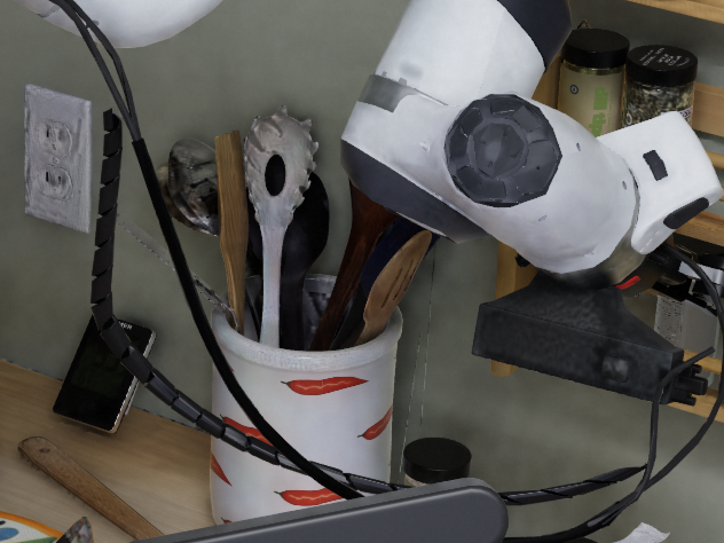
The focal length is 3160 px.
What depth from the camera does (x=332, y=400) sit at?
2313 millimetres

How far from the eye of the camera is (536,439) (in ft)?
7.785

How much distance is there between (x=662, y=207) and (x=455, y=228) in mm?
136

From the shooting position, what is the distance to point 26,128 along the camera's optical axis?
2.541m

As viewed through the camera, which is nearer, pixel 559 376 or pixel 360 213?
pixel 559 376

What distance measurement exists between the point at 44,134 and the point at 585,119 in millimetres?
546

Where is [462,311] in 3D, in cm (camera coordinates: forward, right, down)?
(236.9, 7.5, 3.0)

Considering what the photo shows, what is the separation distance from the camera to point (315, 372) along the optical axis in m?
2.299

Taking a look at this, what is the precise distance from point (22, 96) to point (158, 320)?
0.211 m

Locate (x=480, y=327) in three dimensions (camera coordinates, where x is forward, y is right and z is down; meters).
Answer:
(2.050, 0.077, 0.036)

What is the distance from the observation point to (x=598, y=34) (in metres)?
2.177

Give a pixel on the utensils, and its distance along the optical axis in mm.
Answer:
(262, 133), 2381 mm

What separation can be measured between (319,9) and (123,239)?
0.299 meters

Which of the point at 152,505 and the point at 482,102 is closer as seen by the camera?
the point at 482,102

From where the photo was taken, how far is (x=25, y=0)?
1861 mm

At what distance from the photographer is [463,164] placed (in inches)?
74.22

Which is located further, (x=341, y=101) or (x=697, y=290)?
(x=341, y=101)

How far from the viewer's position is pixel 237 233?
7.747 feet
